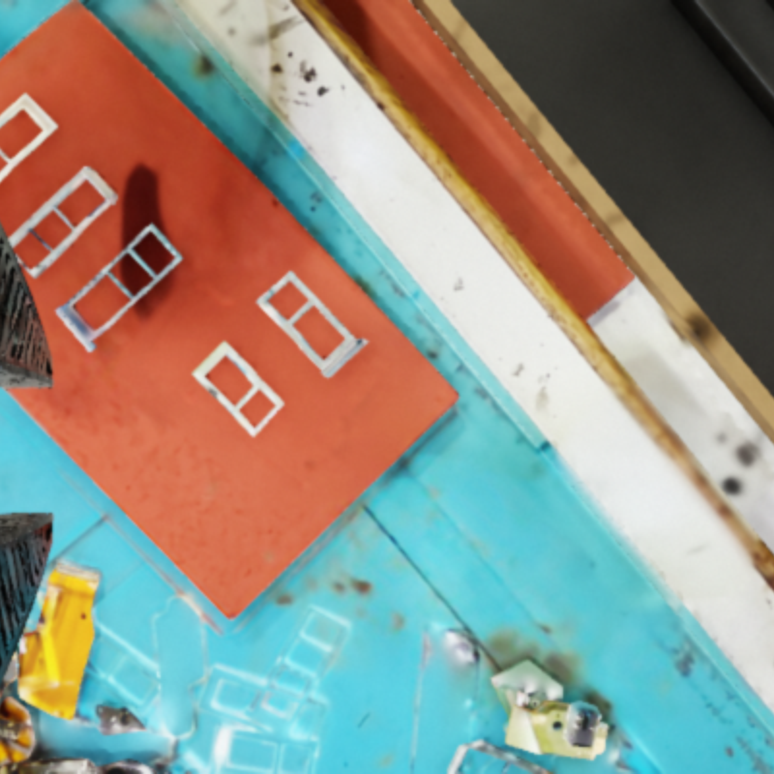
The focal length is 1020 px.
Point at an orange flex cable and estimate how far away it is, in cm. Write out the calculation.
Location: (49, 653)
Endpoints: (39, 708), (75, 567)
Apparent size = sqrt((75 - 39)^2 + (708 - 567)^2) = 146 px
Actual size: about 4.6 cm
Depth = focal length * actual size / apparent size = 1020 * 4.6 / 146 = 32.1 cm
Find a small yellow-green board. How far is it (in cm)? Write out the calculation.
Location: (554, 728)
Endpoints: (509, 719), (607, 734)
Apparent size = sqrt((607 - 509)^2 + (734 - 719)^2) = 99 px
Actual size: about 3.3 cm
Depth = focal length * actual size / apparent size = 1020 * 3.3 / 99 = 34.0 cm
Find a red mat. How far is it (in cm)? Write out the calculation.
Location: (95, 413)
Endpoints: (33, 417), (266, 189)
Apparent size = sqrt((266 - 33)^2 + (417 - 189)^2) = 326 px
Actual size: about 10.2 cm
Depth = focal length * actual size / apparent size = 1020 * 10.2 / 326 = 31.9 cm
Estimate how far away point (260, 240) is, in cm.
32.2
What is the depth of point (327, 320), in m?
0.32
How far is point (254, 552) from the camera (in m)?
0.32
